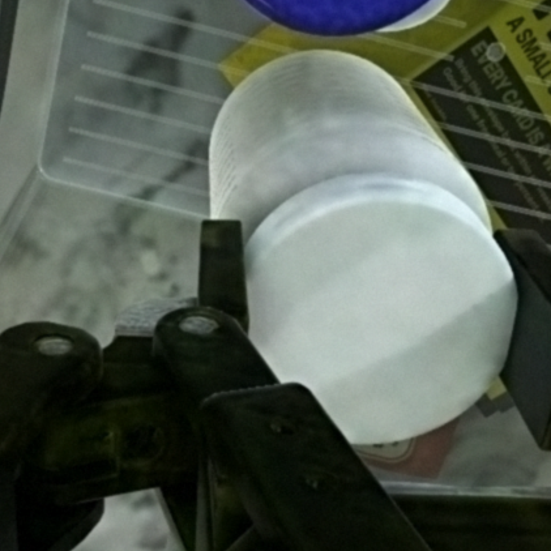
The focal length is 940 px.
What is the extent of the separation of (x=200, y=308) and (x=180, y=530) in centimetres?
2.9

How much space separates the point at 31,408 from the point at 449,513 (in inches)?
1.83

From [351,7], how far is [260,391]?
0.061 m

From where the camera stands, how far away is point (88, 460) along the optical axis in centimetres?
11.9

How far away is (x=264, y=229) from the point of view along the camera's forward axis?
155 mm

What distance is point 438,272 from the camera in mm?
153

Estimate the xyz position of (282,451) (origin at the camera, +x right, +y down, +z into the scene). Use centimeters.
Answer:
(0.1, 1.7, 9.2)

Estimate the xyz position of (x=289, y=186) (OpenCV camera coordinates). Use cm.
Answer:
(0.2, -1.6, 16.7)

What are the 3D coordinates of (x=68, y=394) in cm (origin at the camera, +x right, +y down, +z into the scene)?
(-2.5, 1.4, 11.1)

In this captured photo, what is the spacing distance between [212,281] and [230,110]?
0.086m

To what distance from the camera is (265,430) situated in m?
0.095

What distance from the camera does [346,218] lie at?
147mm

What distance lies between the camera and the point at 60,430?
115mm

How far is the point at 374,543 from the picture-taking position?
8.2 centimetres

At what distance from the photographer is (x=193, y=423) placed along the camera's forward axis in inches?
4.23

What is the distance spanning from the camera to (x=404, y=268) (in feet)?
0.498
